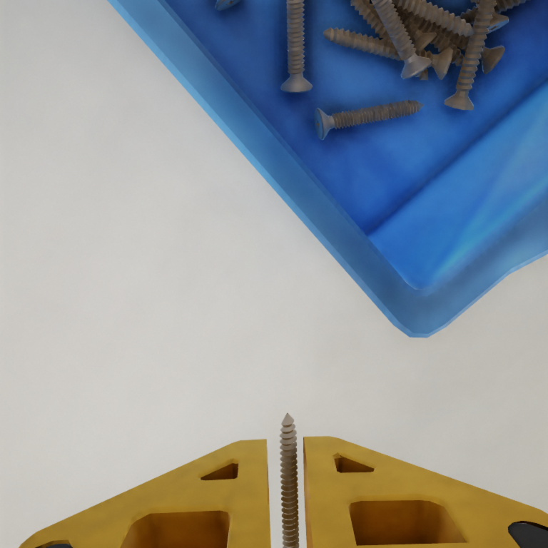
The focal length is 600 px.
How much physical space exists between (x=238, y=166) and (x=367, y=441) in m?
0.080

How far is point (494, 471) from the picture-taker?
0.545 ft

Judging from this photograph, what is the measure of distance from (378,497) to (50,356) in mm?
106

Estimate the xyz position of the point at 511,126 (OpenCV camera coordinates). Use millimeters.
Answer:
(51, -32, 129)

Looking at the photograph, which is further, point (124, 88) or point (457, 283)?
point (124, 88)

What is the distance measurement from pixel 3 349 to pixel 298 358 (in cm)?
7.4

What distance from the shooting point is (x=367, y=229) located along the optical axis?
0.466ft

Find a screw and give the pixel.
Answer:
(400,40)

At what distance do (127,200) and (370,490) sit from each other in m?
0.096

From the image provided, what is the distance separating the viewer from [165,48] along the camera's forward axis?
8.2 centimetres

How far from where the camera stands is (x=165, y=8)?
81mm

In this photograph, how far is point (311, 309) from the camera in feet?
0.498

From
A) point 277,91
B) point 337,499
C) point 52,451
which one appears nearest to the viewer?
point 337,499

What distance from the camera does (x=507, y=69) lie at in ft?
0.448

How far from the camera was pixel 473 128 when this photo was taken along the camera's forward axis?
0.139 meters

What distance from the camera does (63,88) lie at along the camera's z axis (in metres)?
0.136

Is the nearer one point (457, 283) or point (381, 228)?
point (457, 283)

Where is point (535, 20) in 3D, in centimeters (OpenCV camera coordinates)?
(5.9, -5.7, 13.5)
